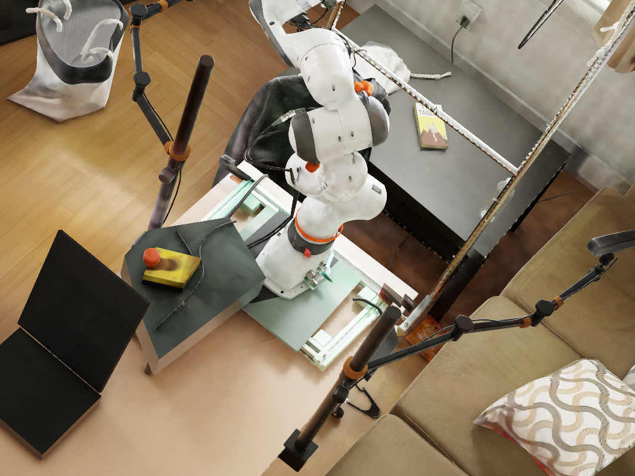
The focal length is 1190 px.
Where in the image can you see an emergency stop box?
(161,266)

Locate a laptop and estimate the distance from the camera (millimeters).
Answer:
(41, 402), 2772 millimeters

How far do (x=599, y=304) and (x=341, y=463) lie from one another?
1038 millimetres

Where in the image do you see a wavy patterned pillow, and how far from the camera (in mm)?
(591, 421), 3247 mm

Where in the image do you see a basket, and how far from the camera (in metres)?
[66,81], 3.750 metres

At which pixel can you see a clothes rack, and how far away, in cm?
[492,211], 353.5 cm

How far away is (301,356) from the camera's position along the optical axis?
10.035 feet

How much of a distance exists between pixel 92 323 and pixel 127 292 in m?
0.162

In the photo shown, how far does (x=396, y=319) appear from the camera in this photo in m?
2.340

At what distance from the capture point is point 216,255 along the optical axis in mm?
2964

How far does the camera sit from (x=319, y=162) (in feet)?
8.503

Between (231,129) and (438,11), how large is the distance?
923 millimetres

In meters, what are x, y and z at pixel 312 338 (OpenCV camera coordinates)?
(-0.012, 0.257, 3.061)

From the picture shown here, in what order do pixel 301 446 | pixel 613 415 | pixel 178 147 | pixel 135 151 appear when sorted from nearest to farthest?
pixel 178 147 < pixel 301 446 < pixel 613 415 < pixel 135 151

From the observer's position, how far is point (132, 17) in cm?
289.9

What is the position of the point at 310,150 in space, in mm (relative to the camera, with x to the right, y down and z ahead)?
(-14, -186, 2548)

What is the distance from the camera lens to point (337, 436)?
12.404 feet

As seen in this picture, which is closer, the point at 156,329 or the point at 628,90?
the point at 156,329

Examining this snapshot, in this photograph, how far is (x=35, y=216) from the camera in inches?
153.72

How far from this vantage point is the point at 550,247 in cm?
380.3

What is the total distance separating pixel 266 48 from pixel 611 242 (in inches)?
83.62

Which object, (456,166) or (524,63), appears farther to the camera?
(524,63)
